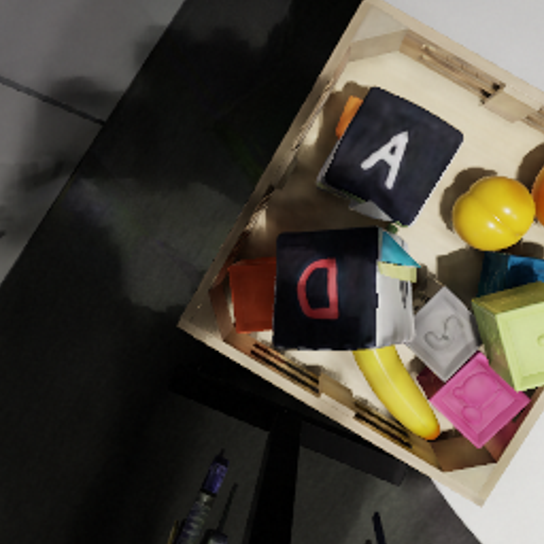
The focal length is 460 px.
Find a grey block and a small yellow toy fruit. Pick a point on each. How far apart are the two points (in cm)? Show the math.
Grey block: at (443, 319), depth ≈ 35.5 cm
Small yellow toy fruit: at (483, 215), depth ≈ 34.7 cm
Gap in the image plane ≈ 8.5 cm
Depth gap = 35.5 - 34.7 = 0.8 cm
Distance = √(gap in the image plane² + depth gap²) = √(8.5² + 0.8²) = 8.5 cm
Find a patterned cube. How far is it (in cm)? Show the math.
Location: (398, 177)
Edge pixels: (336, 132), (437, 183)
Size in pixels = √((437 - 336)² + (183 - 132)²) = 113 px
Actual size ≈ 8.2 cm
Distance = focal length × actual size / size in pixels = 460 × 8.2 / 113 = 33.4 cm
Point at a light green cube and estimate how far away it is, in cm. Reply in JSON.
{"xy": [536, 353], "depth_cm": 30.1}
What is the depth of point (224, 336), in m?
0.37
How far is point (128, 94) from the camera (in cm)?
115.9
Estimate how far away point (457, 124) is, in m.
0.40
